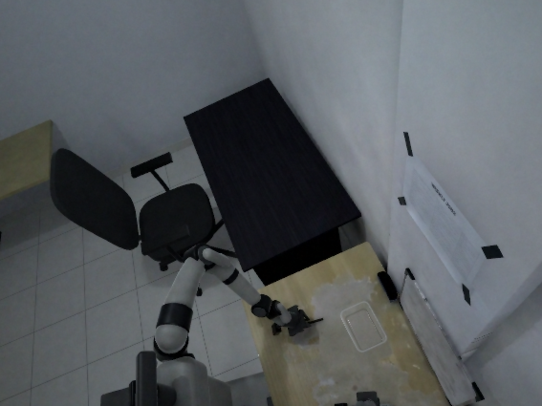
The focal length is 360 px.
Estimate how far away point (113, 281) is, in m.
2.666
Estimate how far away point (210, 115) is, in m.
2.226
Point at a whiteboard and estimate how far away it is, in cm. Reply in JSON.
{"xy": [412, 305], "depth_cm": 123.9}
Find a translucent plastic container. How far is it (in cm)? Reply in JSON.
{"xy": [359, 332], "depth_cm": 137.7}
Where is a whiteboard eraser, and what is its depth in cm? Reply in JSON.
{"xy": [387, 288], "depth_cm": 140.1}
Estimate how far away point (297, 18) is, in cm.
136.0
